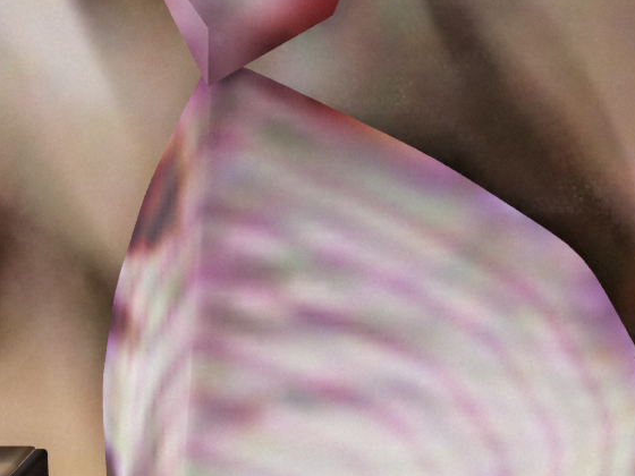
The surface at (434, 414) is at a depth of 3.7 inches.
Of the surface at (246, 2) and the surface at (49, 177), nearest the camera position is the surface at (246, 2).
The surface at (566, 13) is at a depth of 4.4 inches.
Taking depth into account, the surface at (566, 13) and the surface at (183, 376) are 2.5 inches apart.
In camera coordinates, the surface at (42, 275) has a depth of 4.7 inches.
